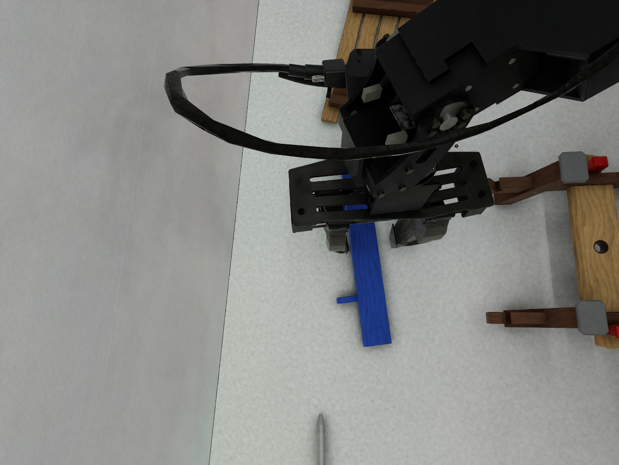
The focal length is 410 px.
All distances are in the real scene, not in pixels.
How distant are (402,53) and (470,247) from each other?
26.9cm

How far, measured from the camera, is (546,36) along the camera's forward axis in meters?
0.166

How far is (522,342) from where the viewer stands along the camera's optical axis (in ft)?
1.300

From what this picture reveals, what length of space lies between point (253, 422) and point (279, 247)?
0.181 m

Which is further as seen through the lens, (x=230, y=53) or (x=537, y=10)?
(x=230, y=53)

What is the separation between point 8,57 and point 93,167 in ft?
0.223

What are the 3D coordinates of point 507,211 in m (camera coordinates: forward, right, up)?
(0.421, 0.201, 0.021)

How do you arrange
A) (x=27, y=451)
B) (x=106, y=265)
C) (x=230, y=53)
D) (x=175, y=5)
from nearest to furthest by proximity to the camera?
(x=27, y=451) < (x=106, y=265) < (x=175, y=5) < (x=230, y=53)

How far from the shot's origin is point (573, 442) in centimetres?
37.4

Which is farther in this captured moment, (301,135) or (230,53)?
(301,135)

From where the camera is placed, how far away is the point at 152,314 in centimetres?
30.3

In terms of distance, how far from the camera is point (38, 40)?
7.66 inches

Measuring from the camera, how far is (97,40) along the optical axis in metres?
0.234

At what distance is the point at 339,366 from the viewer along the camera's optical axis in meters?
0.419

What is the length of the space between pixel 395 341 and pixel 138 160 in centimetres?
29.0

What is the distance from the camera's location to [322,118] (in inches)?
18.32

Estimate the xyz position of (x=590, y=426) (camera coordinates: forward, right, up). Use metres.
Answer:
(0.374, 0.254, -0.175)
